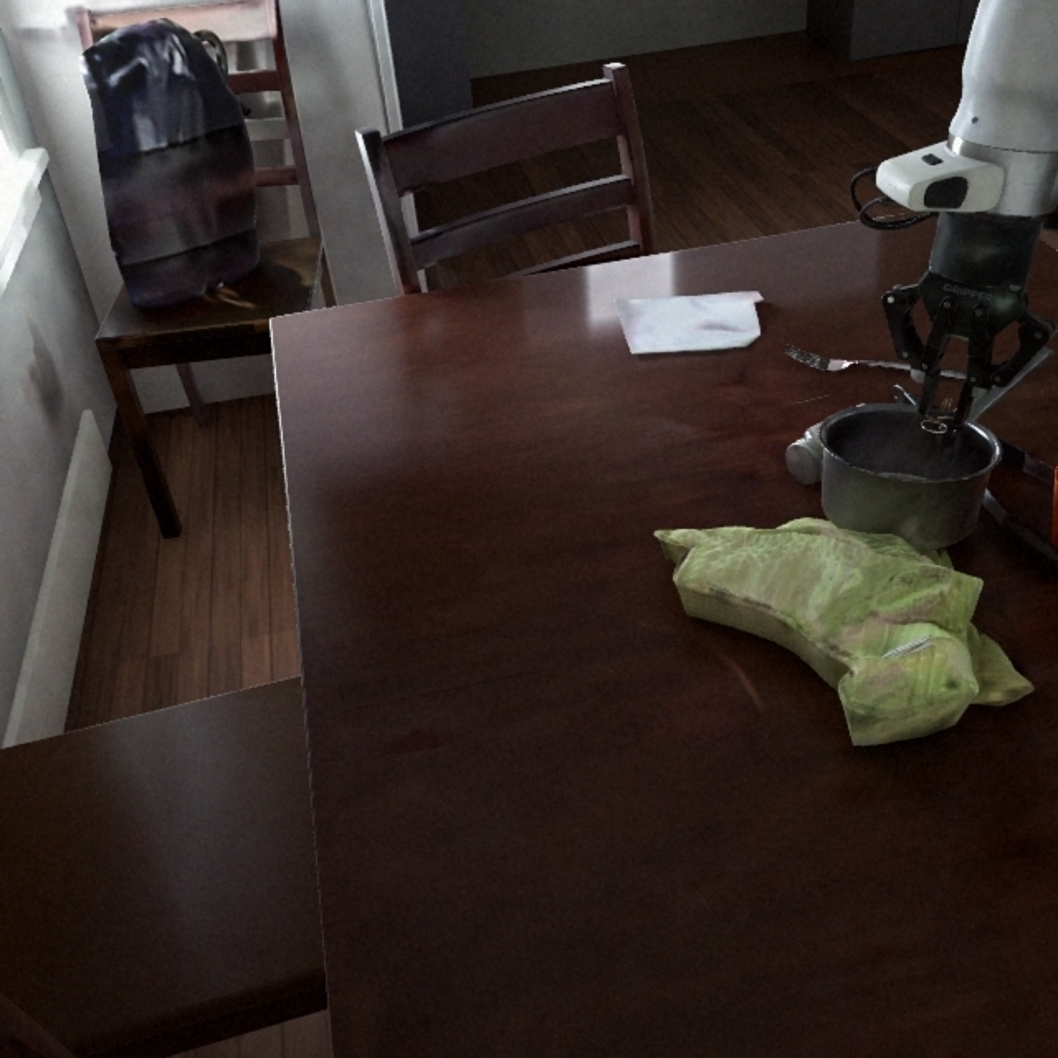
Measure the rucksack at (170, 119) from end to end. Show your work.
Physical span ≈ 49.0 cm
Edge pixels: (153, 20), (201, 294)
Apparent span = √((201 − 153)² + (294 − 20)²) = 278 px
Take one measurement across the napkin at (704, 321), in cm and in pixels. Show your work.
Physical span ≈ 16.4 cm
Edge pixels: (621, 326), (758, 319)
Apparent span = √((758 − 621)² + (326 − 319)²) = 137 px
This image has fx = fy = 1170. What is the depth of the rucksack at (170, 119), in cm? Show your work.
Distance from the camera = focal length × physical span / apparent span = 1170 × 49.0 / 278 = 206.2 cm
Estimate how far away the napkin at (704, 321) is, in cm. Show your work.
Distance from the camera = focal length × physical span / apparent span = 1170 × 16.4 / 137 = 140.1 cm
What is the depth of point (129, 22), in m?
2.303
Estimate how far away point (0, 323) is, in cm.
215.2
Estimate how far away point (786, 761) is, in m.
0.857
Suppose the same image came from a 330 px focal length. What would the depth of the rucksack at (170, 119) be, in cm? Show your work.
Distance from the camera = focal length × physical span / apparent span = 330 × 49.0 / 278 = 58.2 cm
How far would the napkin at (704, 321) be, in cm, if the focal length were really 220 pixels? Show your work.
Distance from the camera = focal length × physical span / apparent span = 220 × 16.4 / 137 = 26.3 cm
